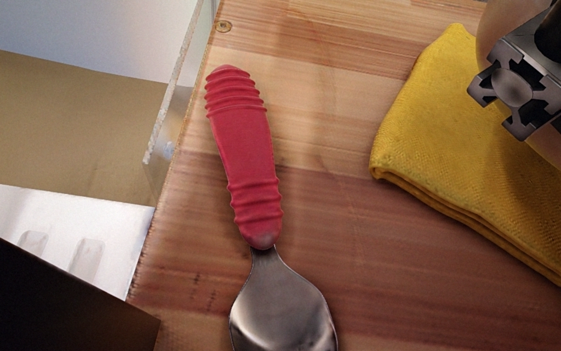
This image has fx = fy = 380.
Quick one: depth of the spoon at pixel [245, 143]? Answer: 0.135 m
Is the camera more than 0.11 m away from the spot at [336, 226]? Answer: yes
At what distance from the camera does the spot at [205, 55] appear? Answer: 0.174 m
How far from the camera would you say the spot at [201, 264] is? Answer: 0.127 m
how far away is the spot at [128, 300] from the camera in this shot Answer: 0.119 m
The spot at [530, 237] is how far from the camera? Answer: 0.136 m
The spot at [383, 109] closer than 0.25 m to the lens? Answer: yes
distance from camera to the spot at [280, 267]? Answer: 0.127 m
